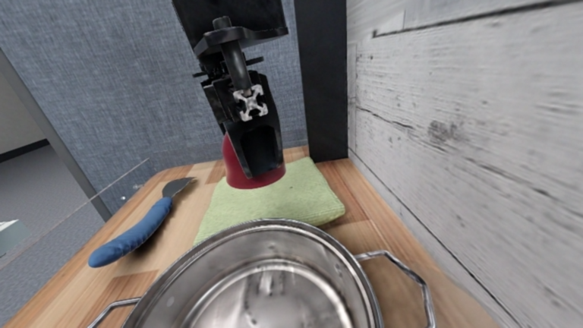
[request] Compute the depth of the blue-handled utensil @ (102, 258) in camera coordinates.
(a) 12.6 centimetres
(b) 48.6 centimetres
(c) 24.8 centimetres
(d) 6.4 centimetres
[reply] a
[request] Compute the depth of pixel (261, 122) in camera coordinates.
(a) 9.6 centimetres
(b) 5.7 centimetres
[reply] a
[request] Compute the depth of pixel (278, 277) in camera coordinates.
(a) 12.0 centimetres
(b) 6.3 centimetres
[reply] a
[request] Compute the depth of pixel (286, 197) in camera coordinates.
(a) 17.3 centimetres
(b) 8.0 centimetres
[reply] a
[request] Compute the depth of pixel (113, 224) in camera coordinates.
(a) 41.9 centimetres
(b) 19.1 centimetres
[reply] b
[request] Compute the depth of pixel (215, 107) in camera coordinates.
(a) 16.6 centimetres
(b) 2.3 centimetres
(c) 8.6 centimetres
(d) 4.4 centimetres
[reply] c
